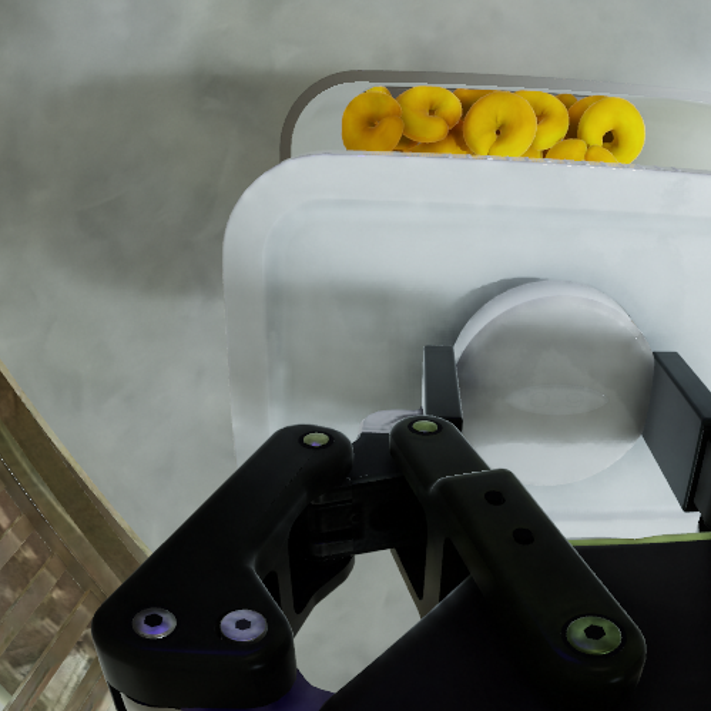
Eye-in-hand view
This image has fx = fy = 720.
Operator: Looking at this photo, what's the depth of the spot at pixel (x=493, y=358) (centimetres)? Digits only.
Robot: 15.9
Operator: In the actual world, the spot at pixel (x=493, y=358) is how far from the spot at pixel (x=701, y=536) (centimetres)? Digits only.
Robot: 7.3
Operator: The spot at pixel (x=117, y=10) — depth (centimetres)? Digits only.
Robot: 34.5
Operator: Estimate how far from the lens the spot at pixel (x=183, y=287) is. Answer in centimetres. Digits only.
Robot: 40.1
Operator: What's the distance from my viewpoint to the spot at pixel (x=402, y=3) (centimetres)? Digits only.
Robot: 33.1
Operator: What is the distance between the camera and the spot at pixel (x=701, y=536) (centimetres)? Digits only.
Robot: 9.4
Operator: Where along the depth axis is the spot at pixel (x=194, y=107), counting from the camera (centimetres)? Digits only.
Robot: 36.2
